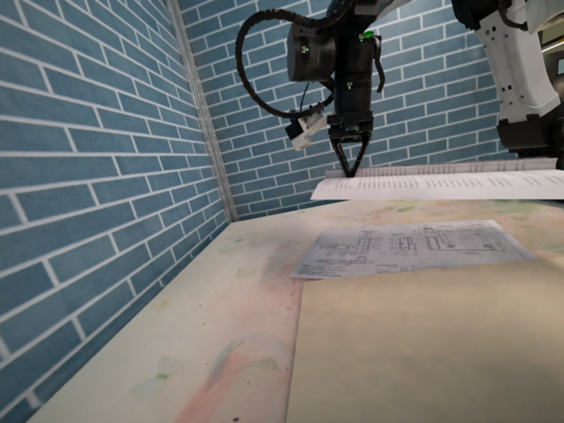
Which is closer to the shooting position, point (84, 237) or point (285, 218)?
point (84, 237)

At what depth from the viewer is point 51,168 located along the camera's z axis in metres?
0.284

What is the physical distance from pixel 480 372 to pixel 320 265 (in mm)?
212

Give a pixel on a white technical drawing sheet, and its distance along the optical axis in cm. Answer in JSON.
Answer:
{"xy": [372, 244], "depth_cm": 38.1}

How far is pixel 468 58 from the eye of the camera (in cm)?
66.0

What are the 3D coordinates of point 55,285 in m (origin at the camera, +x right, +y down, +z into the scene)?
(-0.277, 0.090, 0.266)

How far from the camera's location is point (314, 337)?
0.706 feet

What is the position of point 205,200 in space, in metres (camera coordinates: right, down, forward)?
(-0.241, -0.036, 0.691)

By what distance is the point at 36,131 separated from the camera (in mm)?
275

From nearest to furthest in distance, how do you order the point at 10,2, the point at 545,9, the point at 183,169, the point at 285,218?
1. the point at 545,9
2. the point at 10,2
3. the point at 183,169
4. the point at 285,218

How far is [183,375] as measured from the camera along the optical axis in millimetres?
210

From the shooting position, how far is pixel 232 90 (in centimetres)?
74.0

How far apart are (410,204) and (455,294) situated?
36.9 centimetres

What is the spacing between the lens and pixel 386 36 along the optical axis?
0.659 meters

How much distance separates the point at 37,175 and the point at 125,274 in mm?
181

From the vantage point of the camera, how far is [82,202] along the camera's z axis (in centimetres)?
31.5

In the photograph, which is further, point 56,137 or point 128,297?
point 128,297

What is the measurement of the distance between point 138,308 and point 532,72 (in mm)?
784
